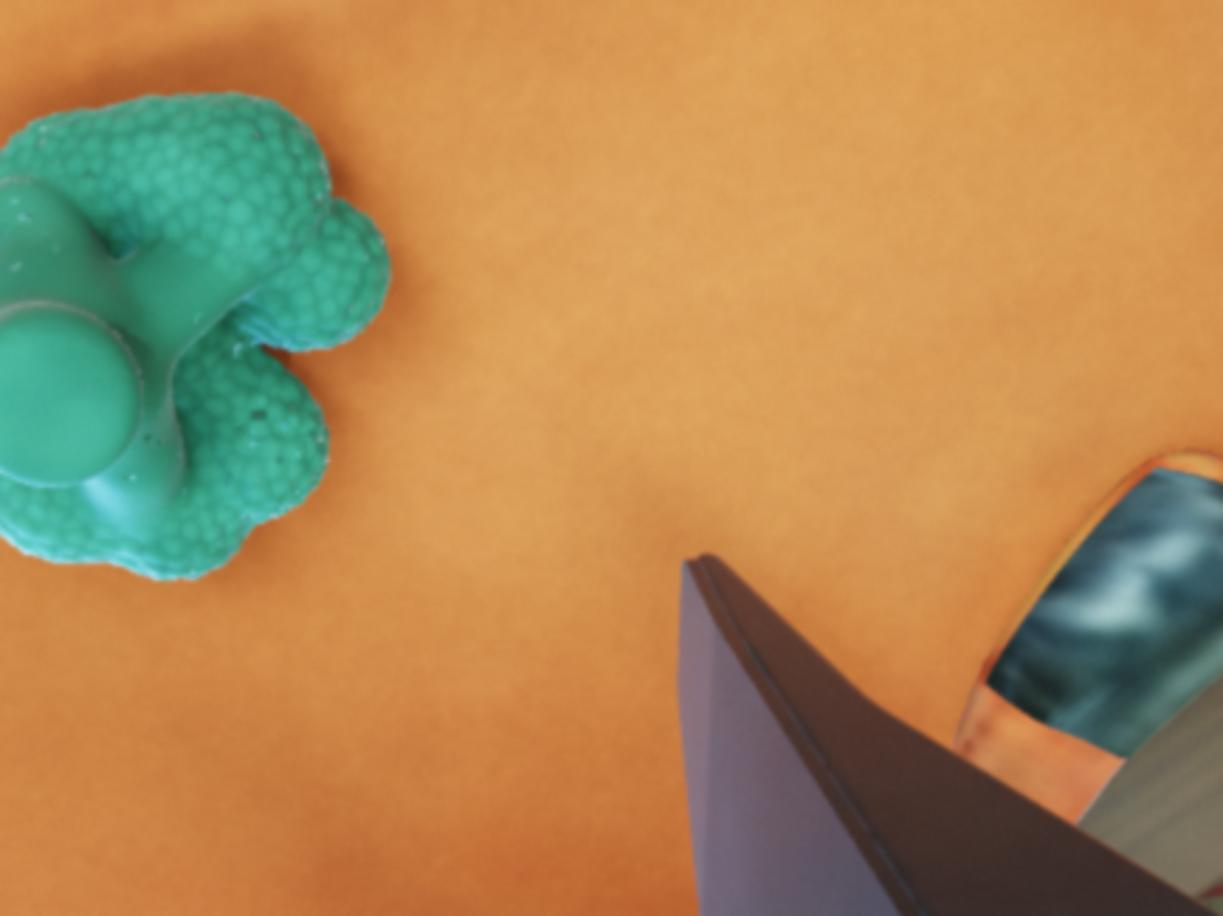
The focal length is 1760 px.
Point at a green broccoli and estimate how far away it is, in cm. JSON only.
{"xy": [150, 348], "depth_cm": 16.9}
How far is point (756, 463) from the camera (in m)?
0.223
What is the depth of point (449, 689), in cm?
23.6
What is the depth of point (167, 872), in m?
0.246
